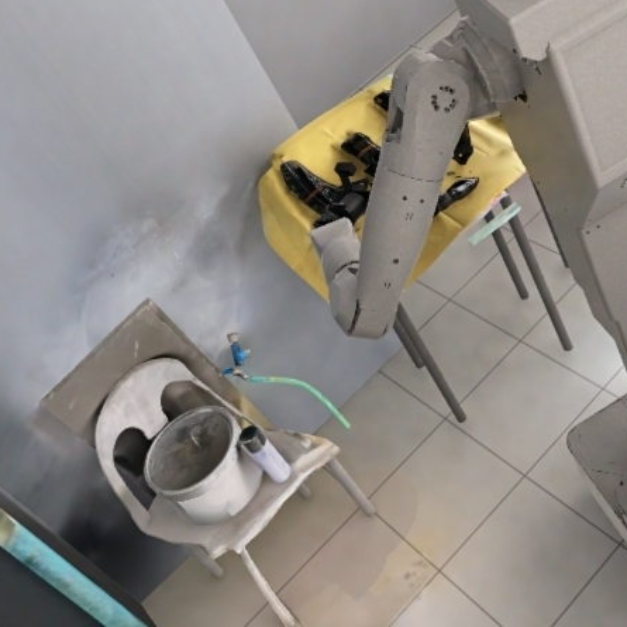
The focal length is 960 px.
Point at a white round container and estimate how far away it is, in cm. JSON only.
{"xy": [245, 479], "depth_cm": 253.6}
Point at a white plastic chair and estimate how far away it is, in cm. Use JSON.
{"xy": [300, 457], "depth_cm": 260.5}
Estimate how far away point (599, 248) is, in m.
1.819
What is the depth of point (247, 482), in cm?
254.1
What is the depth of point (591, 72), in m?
1.389
